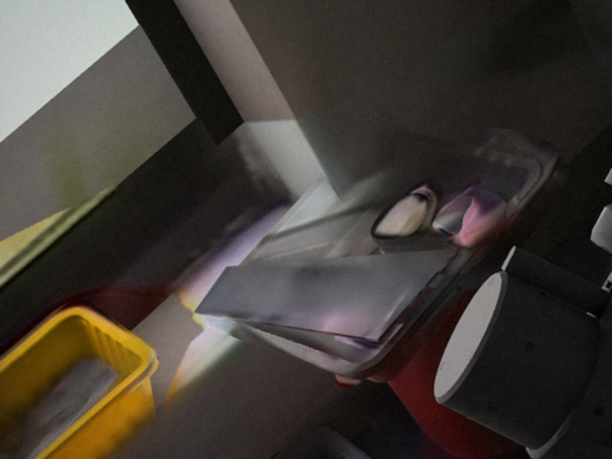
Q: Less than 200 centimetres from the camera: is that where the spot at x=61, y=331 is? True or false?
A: true
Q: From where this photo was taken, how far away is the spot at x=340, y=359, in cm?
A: 148 centimetres
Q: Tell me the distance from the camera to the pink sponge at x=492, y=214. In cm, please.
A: 149 centimetres
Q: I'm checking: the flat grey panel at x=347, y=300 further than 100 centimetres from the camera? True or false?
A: true
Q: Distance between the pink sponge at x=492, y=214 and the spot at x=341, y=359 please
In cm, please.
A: 14 centimetres
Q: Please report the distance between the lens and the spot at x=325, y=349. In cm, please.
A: 155 centimetres
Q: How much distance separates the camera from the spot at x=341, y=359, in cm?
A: 148 centimetres
